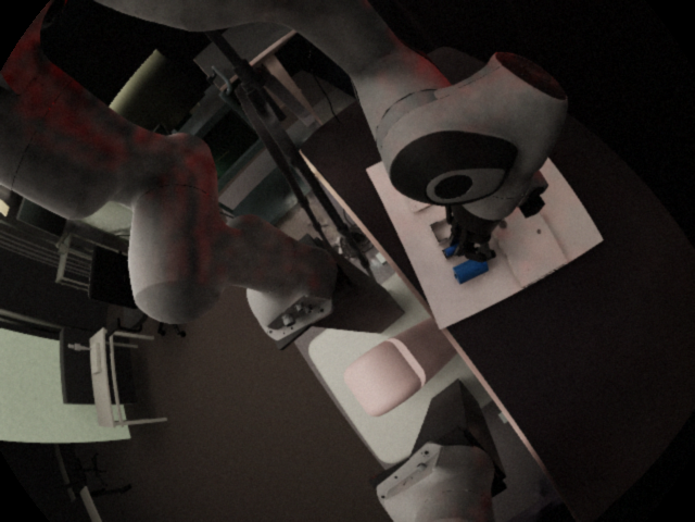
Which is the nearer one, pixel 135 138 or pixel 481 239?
pixel 135 138

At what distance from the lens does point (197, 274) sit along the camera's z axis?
222 millimetres

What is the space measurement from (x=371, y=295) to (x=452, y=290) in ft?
0.835

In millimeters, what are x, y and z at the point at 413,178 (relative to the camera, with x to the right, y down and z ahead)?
(50, -62, 197)

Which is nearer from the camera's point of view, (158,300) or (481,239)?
(158,300)

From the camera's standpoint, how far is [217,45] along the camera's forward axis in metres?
0.340

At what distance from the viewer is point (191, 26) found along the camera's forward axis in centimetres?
7.9

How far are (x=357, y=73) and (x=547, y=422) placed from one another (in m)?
0.590

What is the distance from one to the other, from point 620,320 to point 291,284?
62.3 cm

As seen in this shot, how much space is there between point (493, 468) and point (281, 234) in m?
0.547

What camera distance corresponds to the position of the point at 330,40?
17.6 cm

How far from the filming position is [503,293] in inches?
16.74

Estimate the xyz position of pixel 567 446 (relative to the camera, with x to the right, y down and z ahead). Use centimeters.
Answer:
(39.9, 33.6, 29.7)

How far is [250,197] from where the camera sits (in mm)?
1961

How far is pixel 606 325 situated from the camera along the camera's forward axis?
1.086 feet

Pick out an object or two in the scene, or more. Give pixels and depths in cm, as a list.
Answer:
- large blue cylinder (472, 266): 42.9 cm
- light stand (256, 77): 42.6 cm

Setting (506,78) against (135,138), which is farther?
(135,138)

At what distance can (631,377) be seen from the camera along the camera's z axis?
10.88 inches
